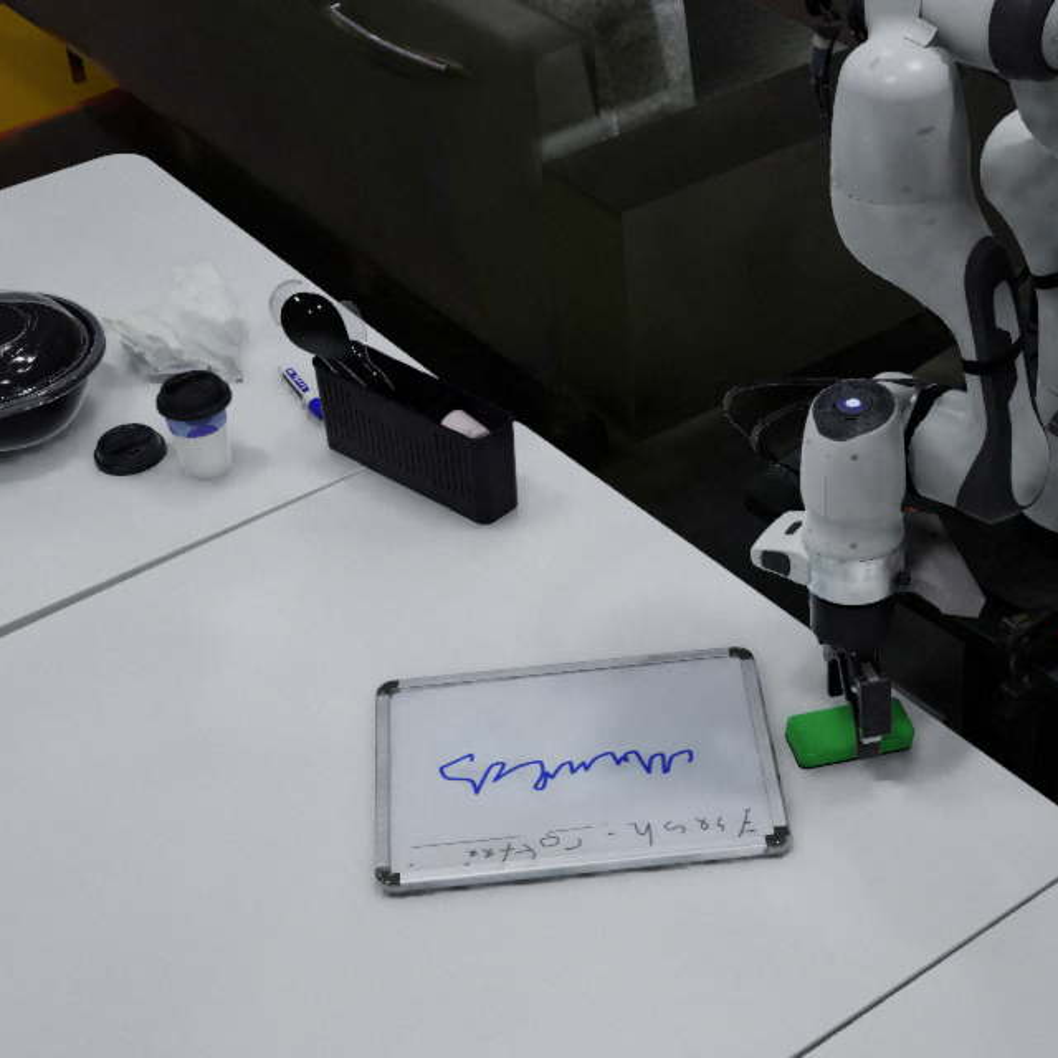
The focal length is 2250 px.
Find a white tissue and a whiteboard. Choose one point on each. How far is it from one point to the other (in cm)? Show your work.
White tissue: pixel (214, 324), depth ~ 267.0 cm
Whiteboard: pixel (544, 802), depth ~ 199.2 cm
Gap across the image ~ 64.9 cm
Depth gap = 267.0 - 199.2 = 67.8 cm
Total distance = sqrt(gap across the image**2 + depth gap**2) = sqrt(64.9**2 + 67.8**2) = 93.9 cm
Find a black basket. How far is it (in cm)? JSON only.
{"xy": [374, 417], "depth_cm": 237.7}
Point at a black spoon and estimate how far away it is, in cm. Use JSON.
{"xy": [321, 339], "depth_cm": 233.6}
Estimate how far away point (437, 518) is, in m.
2.362
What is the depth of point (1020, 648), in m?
2.047
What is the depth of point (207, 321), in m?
2.682
